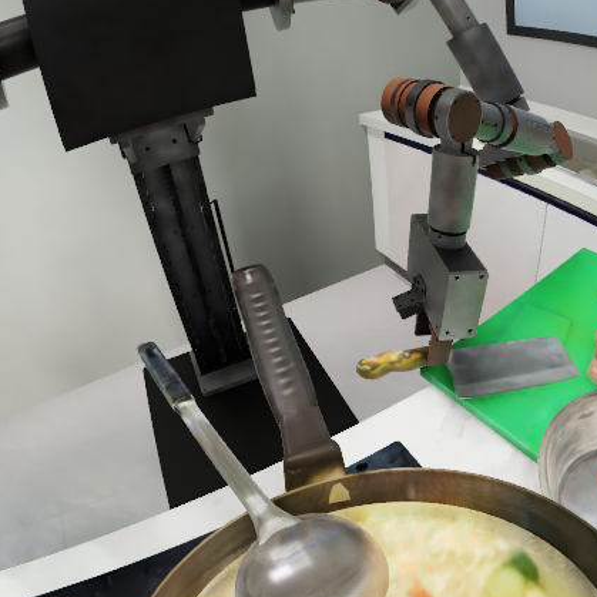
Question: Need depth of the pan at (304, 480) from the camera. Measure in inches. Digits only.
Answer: 11.8

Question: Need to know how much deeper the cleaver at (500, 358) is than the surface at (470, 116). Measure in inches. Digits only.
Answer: 6.5

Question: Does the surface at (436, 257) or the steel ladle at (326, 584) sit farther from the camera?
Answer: surface at (436, 257)

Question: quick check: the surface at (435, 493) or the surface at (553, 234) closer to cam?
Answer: surface at (435, 493)

